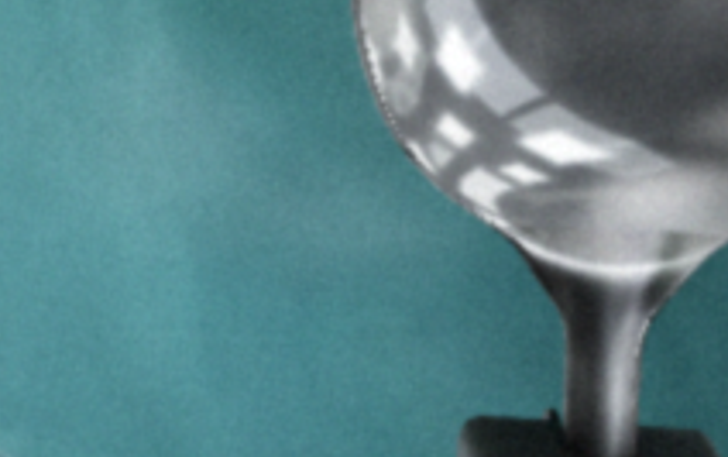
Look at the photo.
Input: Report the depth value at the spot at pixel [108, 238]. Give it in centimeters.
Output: The range from the camera to the spot at pixel [108, 238] is 33 cm.
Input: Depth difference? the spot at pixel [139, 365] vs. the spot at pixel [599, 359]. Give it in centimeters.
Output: The additional distance from the camera to the spot at pixel [139, 365], beyond the spot at pixel [599, 359], is 16 cm.
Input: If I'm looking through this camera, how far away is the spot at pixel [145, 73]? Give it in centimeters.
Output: Relative to the camera, the spot at pixel [145, 73] sits at a depth of 33 cm.
